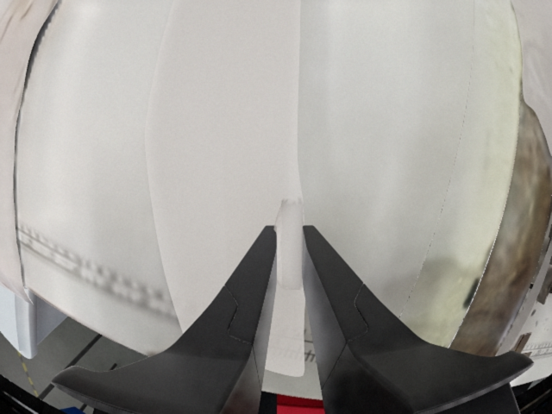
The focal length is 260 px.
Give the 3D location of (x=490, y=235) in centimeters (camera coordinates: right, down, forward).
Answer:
(12.9, 1.7, 12.0)

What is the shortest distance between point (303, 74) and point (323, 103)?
0.67 inches

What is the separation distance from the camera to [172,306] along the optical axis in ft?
0.421

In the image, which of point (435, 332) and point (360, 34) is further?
point (435, 332)

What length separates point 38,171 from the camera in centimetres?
11.7

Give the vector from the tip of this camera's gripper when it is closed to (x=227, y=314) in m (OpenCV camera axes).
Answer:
(-0.014, 0.012, -0.043)

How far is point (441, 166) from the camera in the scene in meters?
0.115

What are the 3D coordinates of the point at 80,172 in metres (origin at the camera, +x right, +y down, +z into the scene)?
(-0.110, -0.020, 0.117)

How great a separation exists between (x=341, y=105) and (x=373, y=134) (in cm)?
2.0

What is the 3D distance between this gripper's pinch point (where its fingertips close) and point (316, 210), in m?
0.029

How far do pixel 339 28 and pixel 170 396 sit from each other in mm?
144

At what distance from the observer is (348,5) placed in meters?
0.102

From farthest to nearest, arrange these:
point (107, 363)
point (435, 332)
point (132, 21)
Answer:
point (107, 363)
point (435, 332)
point (132, 21)

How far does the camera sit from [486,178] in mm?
115

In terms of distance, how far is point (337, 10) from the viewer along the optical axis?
0.103 meters

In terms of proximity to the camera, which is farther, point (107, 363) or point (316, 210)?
point (107, 363)

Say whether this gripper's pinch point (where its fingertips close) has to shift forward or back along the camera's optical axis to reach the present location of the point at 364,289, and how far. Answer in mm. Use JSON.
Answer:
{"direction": "back", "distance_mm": 36}

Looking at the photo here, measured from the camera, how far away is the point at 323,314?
62mm

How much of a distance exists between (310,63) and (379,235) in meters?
0.089

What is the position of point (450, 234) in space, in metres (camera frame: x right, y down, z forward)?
(0.095, 0.015, 0.120)

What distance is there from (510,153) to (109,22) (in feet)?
0.827

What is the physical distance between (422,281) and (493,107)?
11.2 centimetres

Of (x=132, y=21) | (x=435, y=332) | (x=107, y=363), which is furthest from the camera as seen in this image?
(x=107, y=363)

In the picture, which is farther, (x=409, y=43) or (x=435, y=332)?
(x=435, y=332)

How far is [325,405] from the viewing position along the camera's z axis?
6.2 cm

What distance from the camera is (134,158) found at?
11.6 cm

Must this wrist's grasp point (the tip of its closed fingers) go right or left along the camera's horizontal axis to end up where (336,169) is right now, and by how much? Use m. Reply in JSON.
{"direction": "right", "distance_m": 0.024}
